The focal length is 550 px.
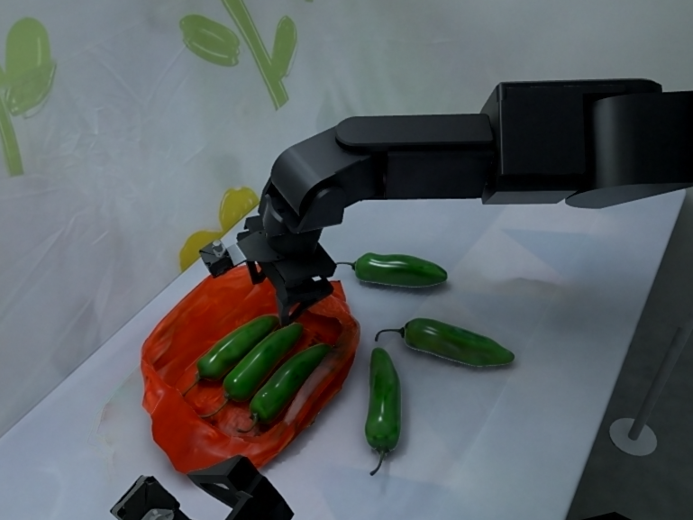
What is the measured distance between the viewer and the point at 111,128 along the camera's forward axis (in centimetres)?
70.8

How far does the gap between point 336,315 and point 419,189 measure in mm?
199

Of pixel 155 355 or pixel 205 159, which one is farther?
pixel 205 159

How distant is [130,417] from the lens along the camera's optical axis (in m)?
0.653

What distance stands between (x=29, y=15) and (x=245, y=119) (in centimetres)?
35.4

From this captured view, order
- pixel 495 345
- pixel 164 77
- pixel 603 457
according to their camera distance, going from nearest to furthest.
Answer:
pixel 495 345, pixel 164 77, pixel 603 457

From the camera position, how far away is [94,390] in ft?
2.264

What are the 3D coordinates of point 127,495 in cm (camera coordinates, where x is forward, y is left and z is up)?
(28.9, 12.0, -12.9)

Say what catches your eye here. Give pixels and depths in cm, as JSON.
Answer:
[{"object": "green pepper", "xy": [238, 389], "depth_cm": 62.7}]

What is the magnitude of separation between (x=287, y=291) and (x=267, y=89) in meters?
0.483

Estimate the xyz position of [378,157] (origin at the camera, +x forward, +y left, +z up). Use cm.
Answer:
(54.2, -3.1, 10.0)

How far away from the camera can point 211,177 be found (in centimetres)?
85.9

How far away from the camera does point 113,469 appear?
1.977ft

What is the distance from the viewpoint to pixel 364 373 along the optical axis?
2.194ft

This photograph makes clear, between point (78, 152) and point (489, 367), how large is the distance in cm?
57.3

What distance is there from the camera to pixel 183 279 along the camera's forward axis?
83.3 cm

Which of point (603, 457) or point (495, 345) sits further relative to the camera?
point (603, 457)

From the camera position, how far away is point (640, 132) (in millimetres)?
521
